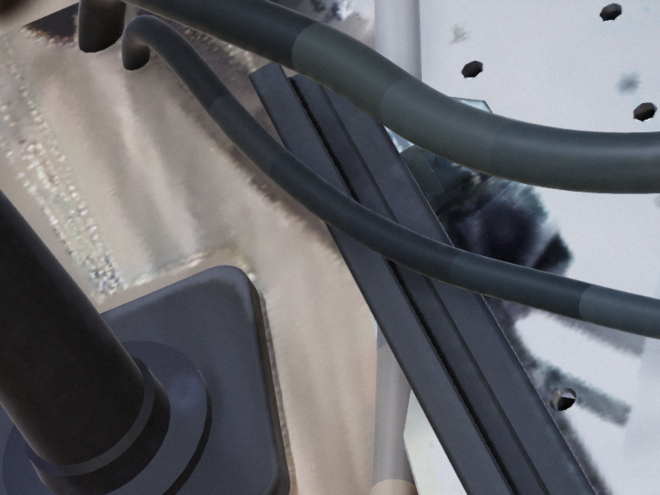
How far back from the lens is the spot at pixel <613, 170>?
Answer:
~22.2 inches
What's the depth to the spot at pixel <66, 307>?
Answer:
~25.1 inches
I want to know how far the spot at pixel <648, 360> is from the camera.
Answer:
~24.6 inches
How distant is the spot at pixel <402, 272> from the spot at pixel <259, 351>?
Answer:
~2.1 inches
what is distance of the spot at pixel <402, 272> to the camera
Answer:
~25.7 inches
